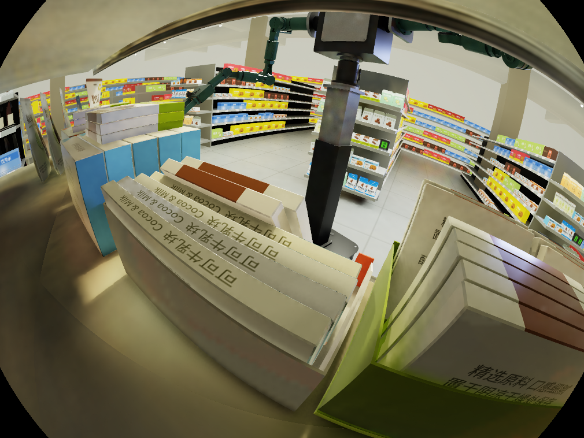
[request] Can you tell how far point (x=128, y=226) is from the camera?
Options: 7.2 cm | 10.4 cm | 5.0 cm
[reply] 10.4 cm
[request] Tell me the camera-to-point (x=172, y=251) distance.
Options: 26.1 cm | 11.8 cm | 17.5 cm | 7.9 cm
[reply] 7.9 cm
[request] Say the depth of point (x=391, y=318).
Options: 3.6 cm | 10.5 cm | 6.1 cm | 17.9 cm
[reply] 10.5 cm
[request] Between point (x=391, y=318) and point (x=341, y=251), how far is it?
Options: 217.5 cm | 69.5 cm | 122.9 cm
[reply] 122.9 cm
